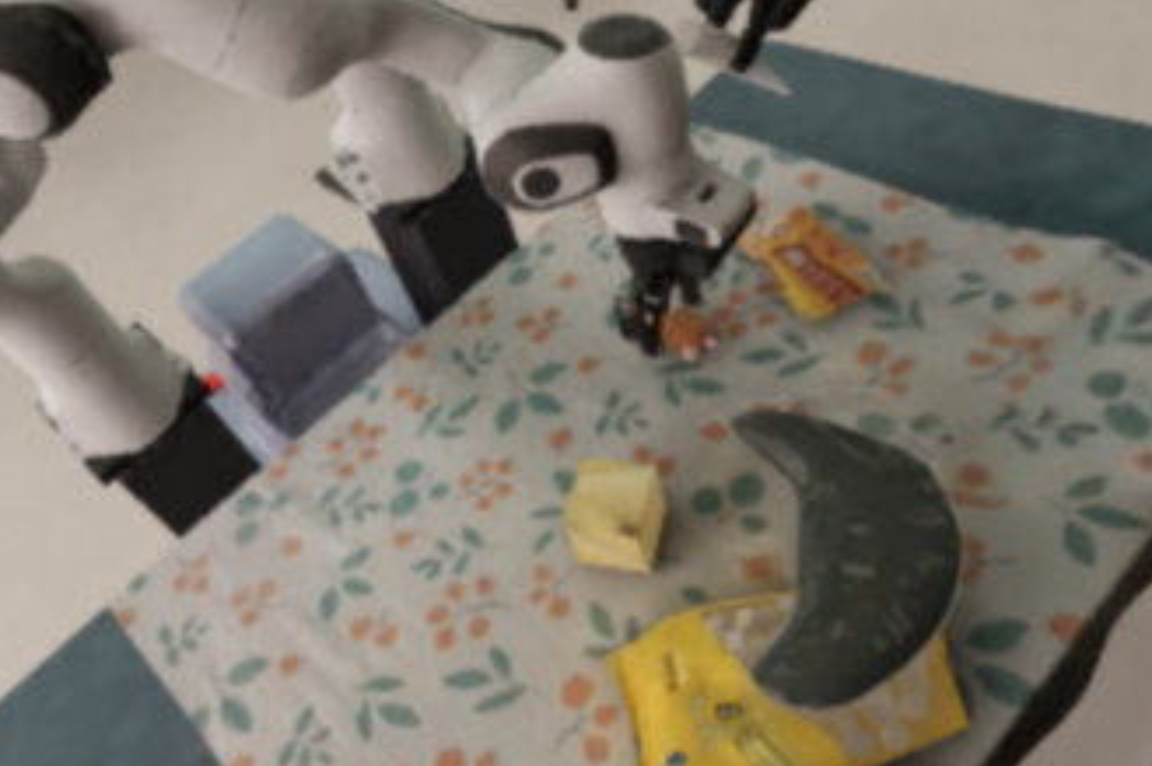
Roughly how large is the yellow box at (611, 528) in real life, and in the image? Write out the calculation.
True size: about 9.4 cm
Edges: (606, 565), (623, 462)
Size in the image = sqrt((623 - 606)^2 + (565 - 462)^2) = 104 px
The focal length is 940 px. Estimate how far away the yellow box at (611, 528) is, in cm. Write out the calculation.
Distance from the camera = focal length * true size / size in the image = 940 * 9.4 / 104 = 85.0 cm
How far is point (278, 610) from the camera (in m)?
0.928
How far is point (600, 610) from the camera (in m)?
0.823
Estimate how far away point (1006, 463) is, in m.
0.791
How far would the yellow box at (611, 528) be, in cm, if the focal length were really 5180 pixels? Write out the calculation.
Distance from the camera = focal length * true size / size in the image = 5180 * 9.4 / 104 = 468.2 cm
